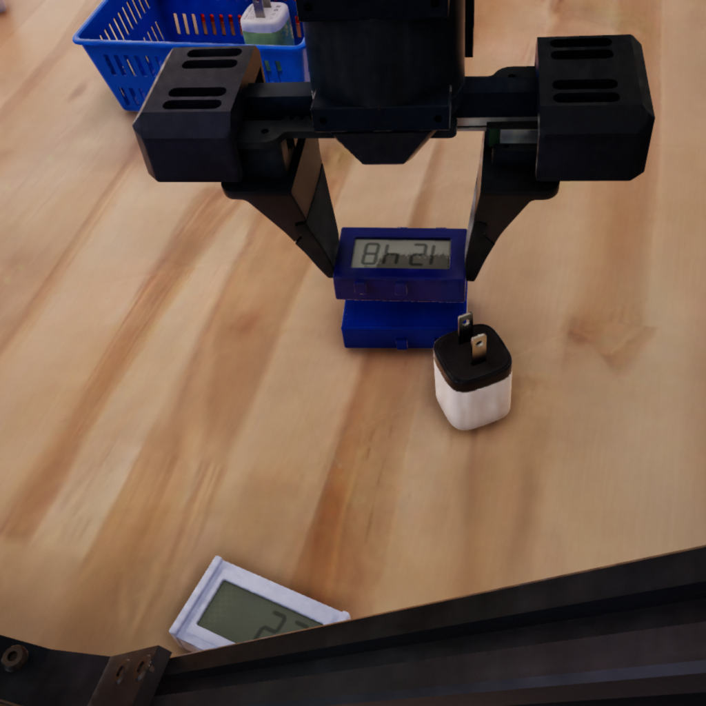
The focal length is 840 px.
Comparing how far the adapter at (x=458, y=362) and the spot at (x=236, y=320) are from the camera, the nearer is the adapter at (x=458, y=362).
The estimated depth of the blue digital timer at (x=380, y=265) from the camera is 37.6 cm.
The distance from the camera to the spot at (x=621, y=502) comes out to 33.8 cm.
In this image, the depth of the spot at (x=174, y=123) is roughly 30.8 cm.
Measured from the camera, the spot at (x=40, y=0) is 68.2 cm away.
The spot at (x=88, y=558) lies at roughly 34.9 cm from the camera.
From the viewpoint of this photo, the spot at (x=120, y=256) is 46.9 cm away.
